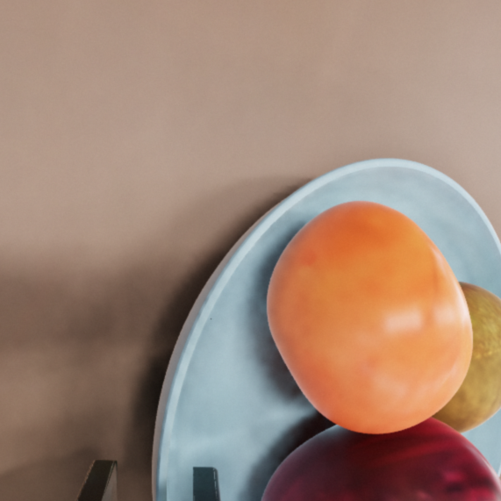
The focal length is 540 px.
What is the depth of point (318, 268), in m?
0.158
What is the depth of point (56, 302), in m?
0.159
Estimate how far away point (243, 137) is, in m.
0.189
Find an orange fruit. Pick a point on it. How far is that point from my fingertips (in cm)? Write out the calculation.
Where the fingertips would meet: pixel (158, 499), depth ~ 16.0 cm
Orange fruit: pixel (387, 286), depth ~ 14.6 cm
Ahead = object depth - fingertip depth = 14.6 - 16.0 = -1.4 cm
Right of the fingertips ~ 6.3 cm
Down from the fingertips ~ -6.3 cm
Total distance = sqrt(ahead**2 + right**2 + down**2) = sqrt((-1.4)**2 + 6.3**2 + (-6.3)**2) = 9.0 cm
